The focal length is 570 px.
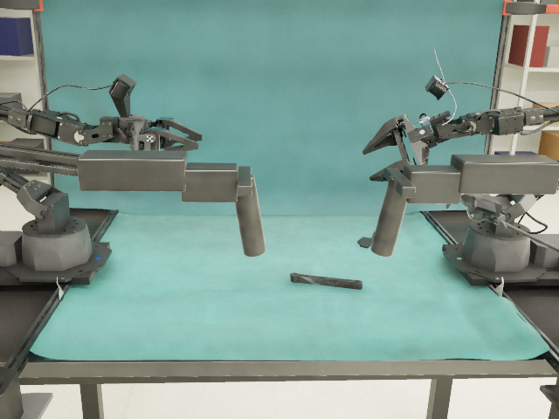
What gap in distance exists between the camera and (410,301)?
3.677 feet

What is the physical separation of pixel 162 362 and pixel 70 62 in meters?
0.893

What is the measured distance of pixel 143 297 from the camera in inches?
43.63

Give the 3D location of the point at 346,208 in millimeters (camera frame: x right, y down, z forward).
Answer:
(188, -4, 1597)

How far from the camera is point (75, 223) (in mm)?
1179

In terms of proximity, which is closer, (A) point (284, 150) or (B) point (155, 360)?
(B) point (155, 360)

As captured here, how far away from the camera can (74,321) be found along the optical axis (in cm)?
101.1

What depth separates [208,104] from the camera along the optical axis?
150.1 centimetres

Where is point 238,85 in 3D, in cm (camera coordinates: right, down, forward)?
(-10.7, -32.4, 149.3)

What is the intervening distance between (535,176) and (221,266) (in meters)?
0.769

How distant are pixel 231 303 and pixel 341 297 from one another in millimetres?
220

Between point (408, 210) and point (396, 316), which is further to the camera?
point (408, 210)

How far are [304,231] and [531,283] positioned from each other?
551 millimetres

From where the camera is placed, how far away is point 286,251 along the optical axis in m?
1.339

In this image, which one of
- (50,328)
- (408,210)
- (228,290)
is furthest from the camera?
(408,210)

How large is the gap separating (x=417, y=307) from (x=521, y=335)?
0.194 meters

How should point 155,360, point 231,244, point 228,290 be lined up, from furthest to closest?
1. point 231,244
2. point 228,290
3. point 155,360

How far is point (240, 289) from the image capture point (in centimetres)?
115.1

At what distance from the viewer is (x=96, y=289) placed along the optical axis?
1.130m

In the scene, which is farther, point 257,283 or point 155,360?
point 257,283

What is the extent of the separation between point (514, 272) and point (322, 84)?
677mm

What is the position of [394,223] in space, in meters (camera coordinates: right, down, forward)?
(0.128, 0.016, 0.634)

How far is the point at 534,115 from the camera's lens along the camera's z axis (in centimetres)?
112.0
